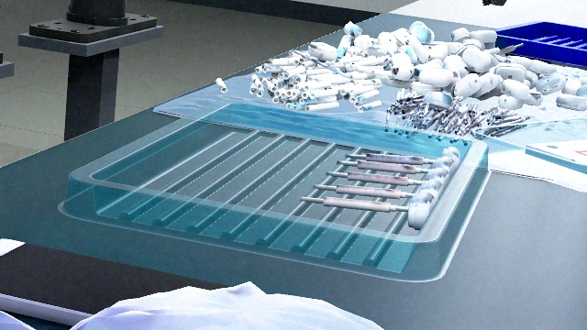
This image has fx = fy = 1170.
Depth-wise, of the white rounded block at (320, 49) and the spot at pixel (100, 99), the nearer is the white rounded block at (320, 49).
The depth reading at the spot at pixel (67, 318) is 515 mm.
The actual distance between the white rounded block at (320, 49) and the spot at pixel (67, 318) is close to 653 mm.
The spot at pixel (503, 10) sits 2152 mm from the camera.
